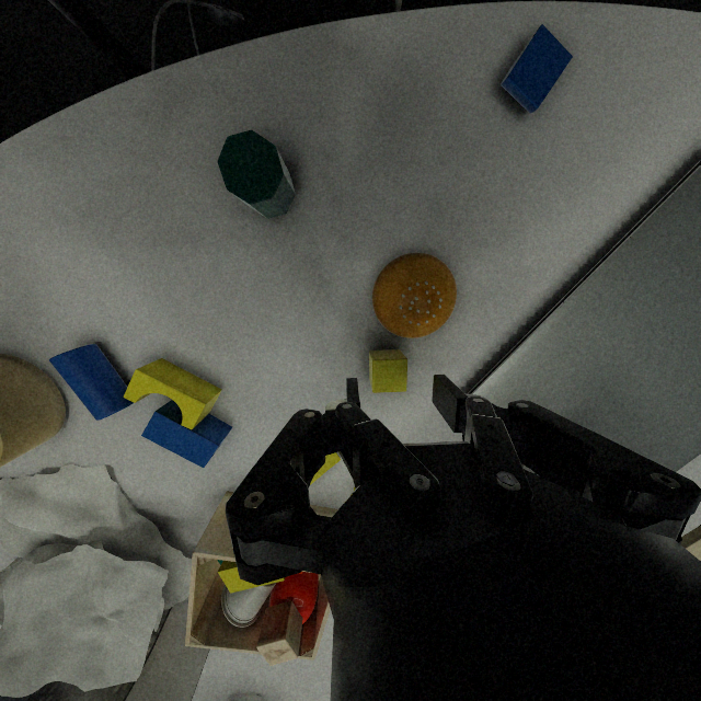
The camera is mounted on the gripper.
* **estimated 3D distance, the wooden cube at 284,635 to the blue cylinder block at 71,365:** 29.9 centimeters
* **estimated 3D distance, the white napkin at 81,616 to the dark green prism block at 250,165:** 41.8 centimeters
* **estimated 3D distance, the yellow arch block at 148,381 to the blue long block at 204,438:** 6.5 centimeters
* **estimated 3D distance, pixel 526,211 to the orange domed toy at 416,284:** 11.0 centimeters
* **estimated 3D distance, pixel 150,163 to pixel 582,438:** 30.9 centimeters
* **estimated 3D distance, pixel 105,607 to pixel 41,0:** 140.1 centimeters
* **viewer distance to the dark green prism block at 250,165:** 15.1 centimeters
* **distance camera to the wooden cube at 284,635:** 22.3 centimeters
